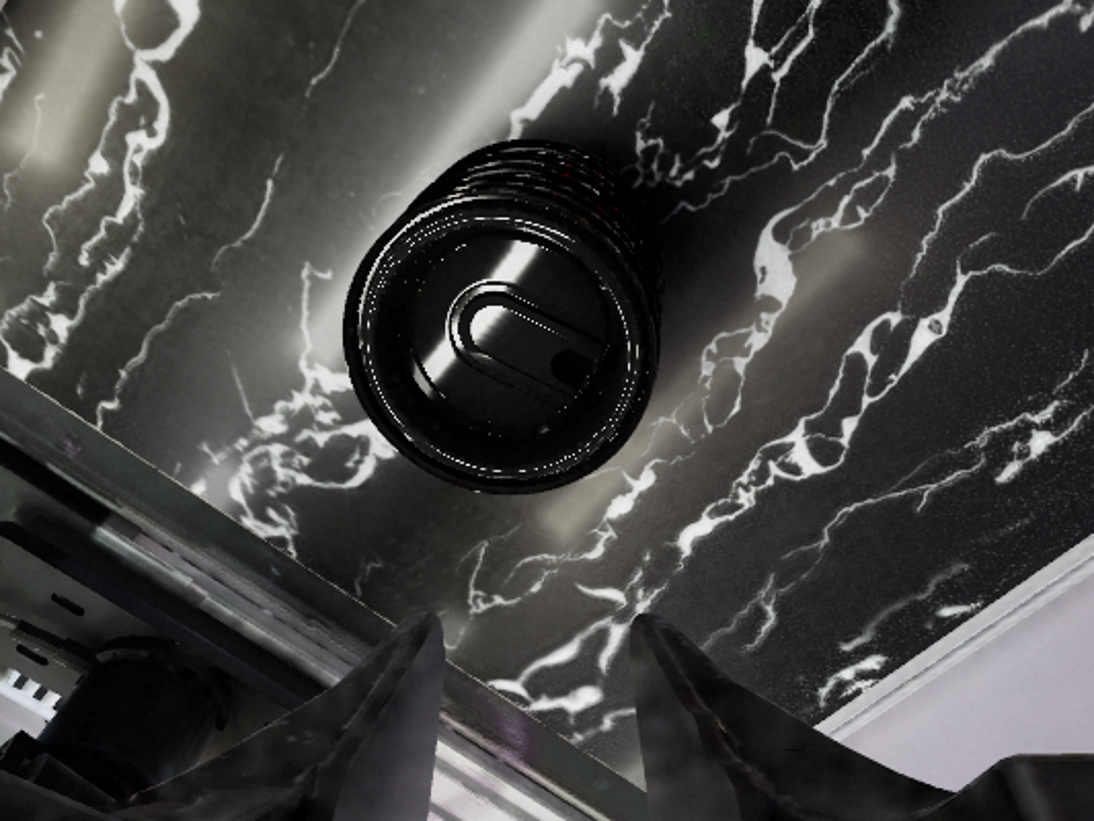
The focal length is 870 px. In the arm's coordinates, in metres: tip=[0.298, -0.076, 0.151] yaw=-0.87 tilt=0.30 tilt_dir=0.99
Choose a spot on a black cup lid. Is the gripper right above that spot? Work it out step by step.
Black cup lid: pixel (487, 298)
Spot straight below the gripper: (578, 322)
Offset right in the image: about -0.027 m
Offset up in the image: about 0.007 m
Image right, in the arm's axes = (cos(yaw), sin(yaw)) = (cos(-0.87), sin(-0.87)) = (0.645, -0.764)
Image up, in the arm's axes = (-sin(yaw), cos(yaw)) = (0.764, 0.645)
Move = offset right * image right + offset up * image up = -0.027 * (0.645, -0.764) + 0.007 * (0.764, 0.645) = (-0.012, 0.025) m
New position = tip + move = (0.298, -0.076) + (-0.012, 0.025) = (0.286, -0.051) m
Length of the move = sqrt((-0.012)^2 + 0.025^2) = 0.028 m
Lined up (within 0.02 m)? 0.028 >= 0.02, so no
